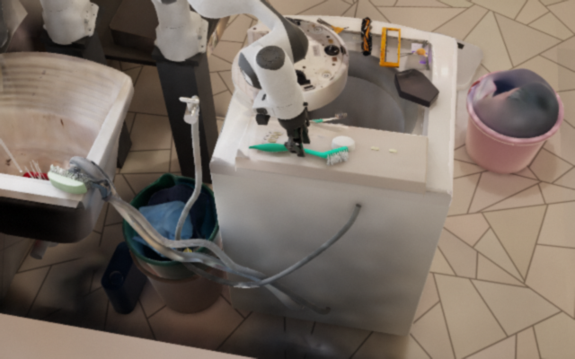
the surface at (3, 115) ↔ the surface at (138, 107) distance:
1.01 m.
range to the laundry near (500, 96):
2.83 m.
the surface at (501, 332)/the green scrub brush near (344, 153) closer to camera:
The green scrub brush near (344, 153).
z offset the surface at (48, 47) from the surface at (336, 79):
0.51 m.
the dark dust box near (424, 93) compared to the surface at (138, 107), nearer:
The dark dust box near (424, 93).
